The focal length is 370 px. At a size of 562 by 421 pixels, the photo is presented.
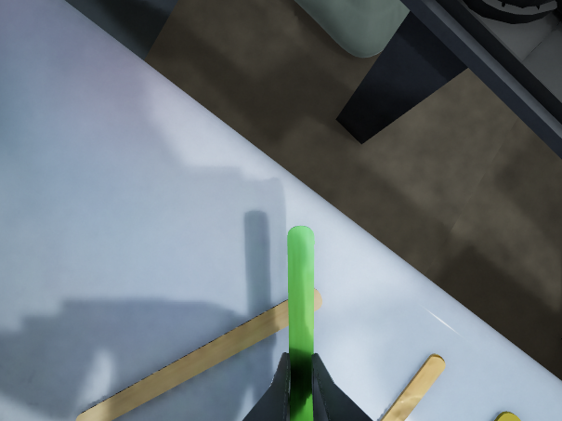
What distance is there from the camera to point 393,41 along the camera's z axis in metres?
0.272

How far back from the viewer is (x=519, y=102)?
0.624 ft

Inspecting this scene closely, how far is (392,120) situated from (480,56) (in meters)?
0.197

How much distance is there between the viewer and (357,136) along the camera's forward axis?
512 mm

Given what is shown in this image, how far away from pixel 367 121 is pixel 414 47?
0.590 ft

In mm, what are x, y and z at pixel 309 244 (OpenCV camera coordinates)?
(13, 15, 159)

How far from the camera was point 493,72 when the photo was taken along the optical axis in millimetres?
188

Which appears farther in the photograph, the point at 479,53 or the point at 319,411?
the point at 479,53

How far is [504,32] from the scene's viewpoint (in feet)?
0.580

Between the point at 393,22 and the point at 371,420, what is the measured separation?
0.487 meters

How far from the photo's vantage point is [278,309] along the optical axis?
18.9cm

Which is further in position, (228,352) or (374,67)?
(374,67)

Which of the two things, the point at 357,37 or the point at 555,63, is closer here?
the point at 555,63

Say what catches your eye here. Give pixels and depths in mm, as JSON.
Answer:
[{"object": "plain popsicle stick", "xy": [160, 377], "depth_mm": 189}]

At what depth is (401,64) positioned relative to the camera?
0.945 ft

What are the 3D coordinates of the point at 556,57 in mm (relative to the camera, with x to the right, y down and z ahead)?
(134, -74, 176)

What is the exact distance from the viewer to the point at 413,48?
0.261 m

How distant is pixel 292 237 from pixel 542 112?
5.75 inches
